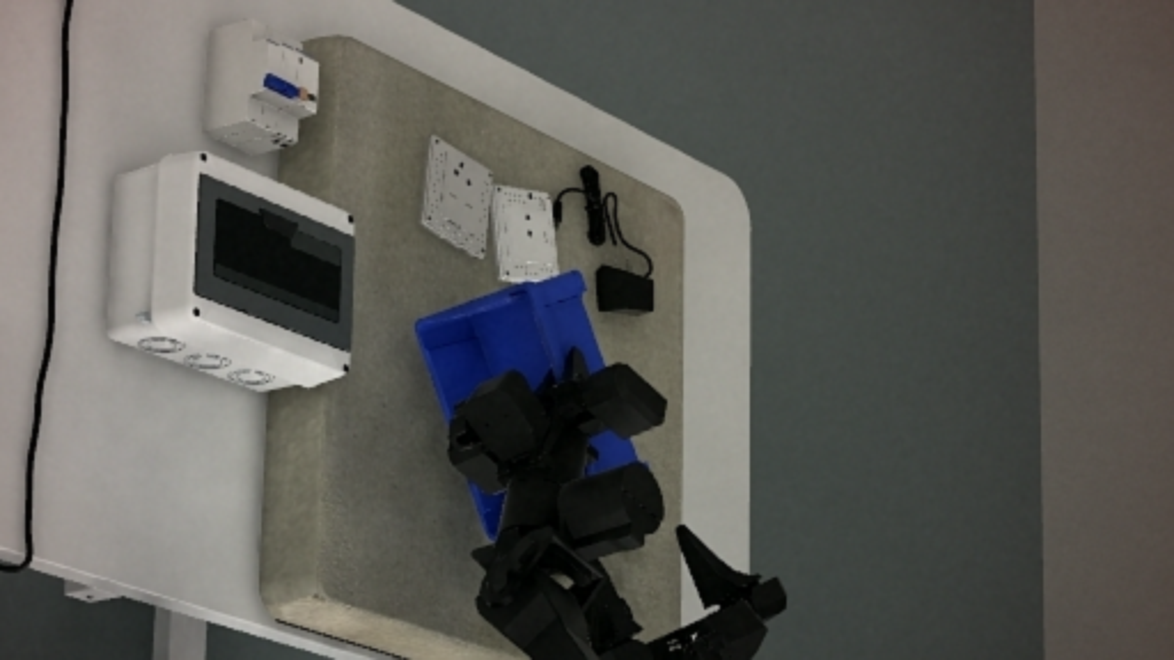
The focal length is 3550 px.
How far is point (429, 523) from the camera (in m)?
2.969
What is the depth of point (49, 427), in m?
2.710
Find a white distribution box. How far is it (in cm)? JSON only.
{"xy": [202, 305], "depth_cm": 273.5}
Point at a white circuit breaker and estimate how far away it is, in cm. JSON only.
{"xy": [241, 58], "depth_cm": 291.0}
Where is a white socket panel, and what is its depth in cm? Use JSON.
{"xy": [448, 209], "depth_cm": 305.1}
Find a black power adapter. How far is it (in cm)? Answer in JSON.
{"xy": [631, 294], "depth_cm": 321.4}
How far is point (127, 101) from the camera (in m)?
2.847
